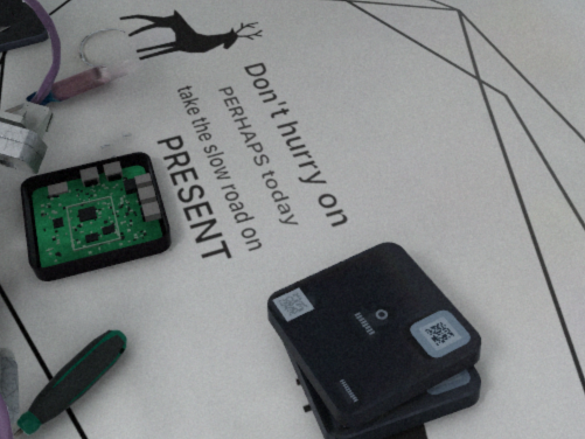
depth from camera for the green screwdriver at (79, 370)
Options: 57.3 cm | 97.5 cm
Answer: 57.3 cm
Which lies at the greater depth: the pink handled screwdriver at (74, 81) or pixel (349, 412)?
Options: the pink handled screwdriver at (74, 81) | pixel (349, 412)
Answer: the pink handled screwdriver at (74, 81)
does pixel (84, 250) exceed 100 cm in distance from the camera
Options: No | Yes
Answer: No
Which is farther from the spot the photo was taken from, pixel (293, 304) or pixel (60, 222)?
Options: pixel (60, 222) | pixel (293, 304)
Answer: pixel (60, 222)
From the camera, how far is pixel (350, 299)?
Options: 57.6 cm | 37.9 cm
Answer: 57.6 cm
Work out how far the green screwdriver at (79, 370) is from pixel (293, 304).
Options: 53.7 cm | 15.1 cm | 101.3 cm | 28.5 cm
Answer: 15.1 cm
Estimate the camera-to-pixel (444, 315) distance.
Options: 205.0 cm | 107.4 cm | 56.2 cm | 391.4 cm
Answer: 56.2 cm
